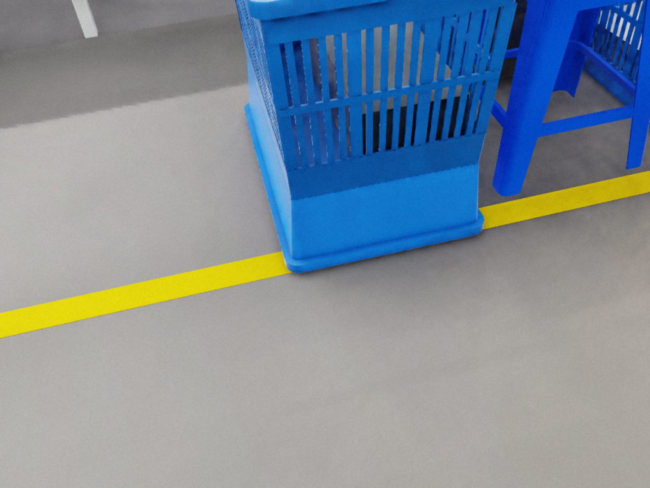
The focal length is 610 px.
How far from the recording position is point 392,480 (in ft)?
2.987

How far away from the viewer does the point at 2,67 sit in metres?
1.860

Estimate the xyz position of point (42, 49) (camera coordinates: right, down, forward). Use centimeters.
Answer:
(-89.8, -61.6, 192.7)

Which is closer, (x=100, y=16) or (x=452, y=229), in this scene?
(x=452, y=229)

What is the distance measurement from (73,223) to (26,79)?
71.3 centimetres

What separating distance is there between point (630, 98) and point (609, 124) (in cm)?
9.8

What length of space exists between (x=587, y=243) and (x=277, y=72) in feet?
2.376

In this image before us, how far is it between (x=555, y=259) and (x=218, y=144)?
0.842 meters

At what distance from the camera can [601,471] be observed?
903 millimetres

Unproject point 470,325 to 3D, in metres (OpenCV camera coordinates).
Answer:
(0.263, 0.148, 1.099)

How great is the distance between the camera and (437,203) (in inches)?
46.85

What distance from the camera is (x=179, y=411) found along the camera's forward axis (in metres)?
1.009

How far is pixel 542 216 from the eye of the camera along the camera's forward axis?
4.211 ft

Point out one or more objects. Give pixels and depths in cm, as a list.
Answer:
- low blue crate (360, 221): 117.4 cm

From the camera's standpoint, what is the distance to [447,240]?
1.244 metres

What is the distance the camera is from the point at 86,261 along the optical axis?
126.3 cm

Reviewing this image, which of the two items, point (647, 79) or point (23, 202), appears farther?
point (23, 202)

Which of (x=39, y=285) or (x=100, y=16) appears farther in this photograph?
(x=100, y=16)
